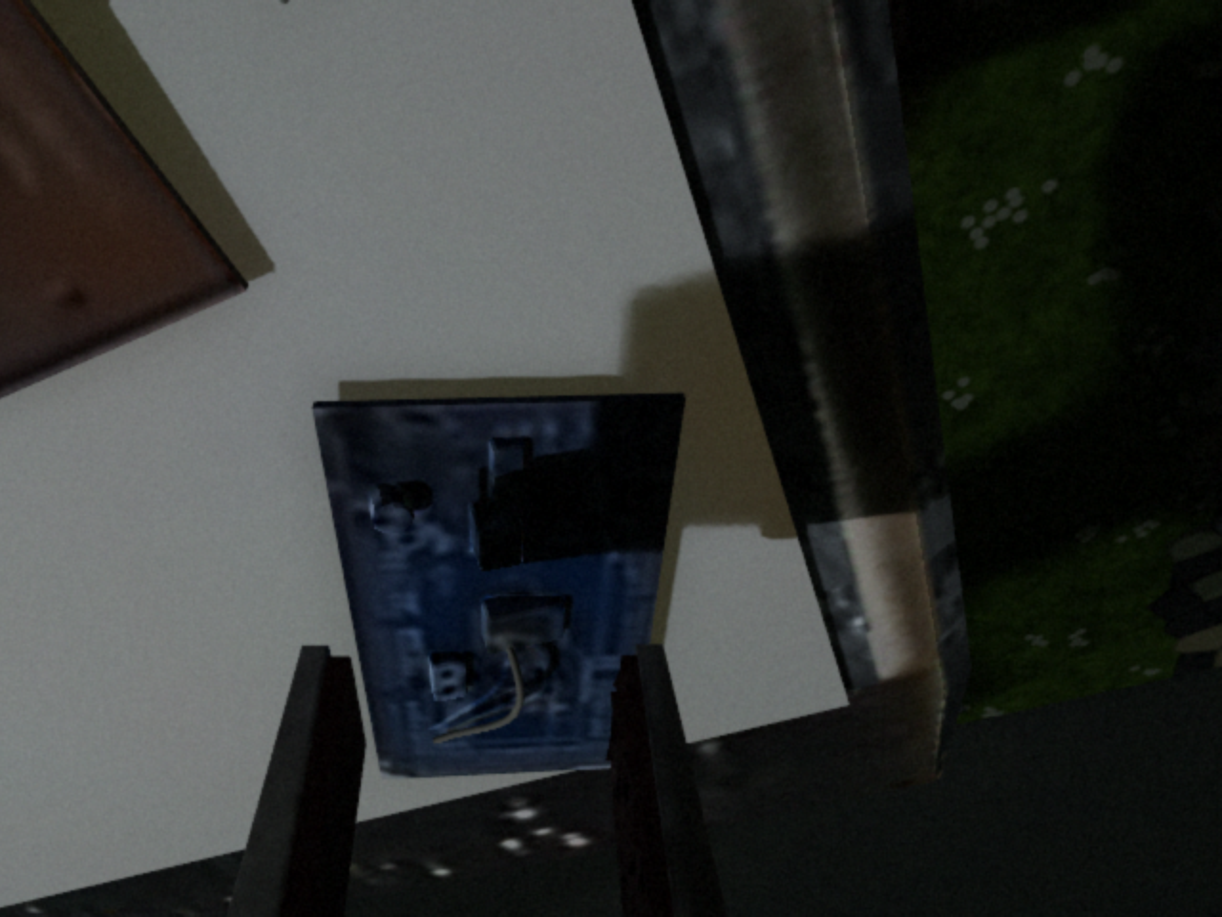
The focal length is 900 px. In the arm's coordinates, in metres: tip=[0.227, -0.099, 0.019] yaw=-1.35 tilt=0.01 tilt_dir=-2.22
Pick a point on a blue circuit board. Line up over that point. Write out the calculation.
Blue circuit board: at (537, 501)
Going straight down, the gripper lands at: (485, 570)
Gap right in the picture ≈ 0.008 m
Gap up in the picture ≈ 0.008 m
Picture right, in the arm's axes = (cos(yaw), sin(yaw)) = (cos(-1.35), sin(-1.35)) = (0.219, -0.976)
Picture up, in the arm's axes = (-sin(yaw), cos(yaw)) = (0.976, 0.219)
Move = gap right × picture right + gap up × picture up = 0.008 × (0.219, -0.976) + 0.008 × (0.976, 0.219) = (0.010, -0.006) m
Goal = tip + move = (0.227, -0.099) + (0.010, -0.006) = (0.237, -0.105) m
Length of the move = √(0.010² + (-0.006)²) = 0.012 m
Lined up to begin with (within 0.02 m)? 0.012 < 0.02, so yes
